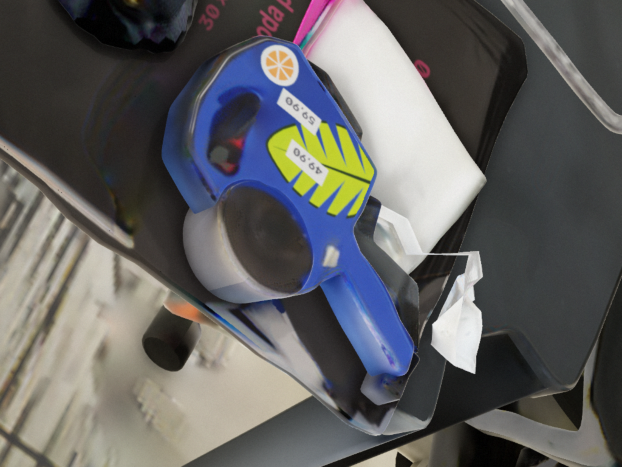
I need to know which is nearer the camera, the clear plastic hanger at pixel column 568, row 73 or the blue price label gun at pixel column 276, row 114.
The blue price label gun is nearer the lens.
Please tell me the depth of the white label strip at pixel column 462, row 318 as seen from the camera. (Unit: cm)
I'd say 139 centimetres.
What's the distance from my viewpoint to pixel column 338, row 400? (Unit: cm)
Looks like 135 centimetres.
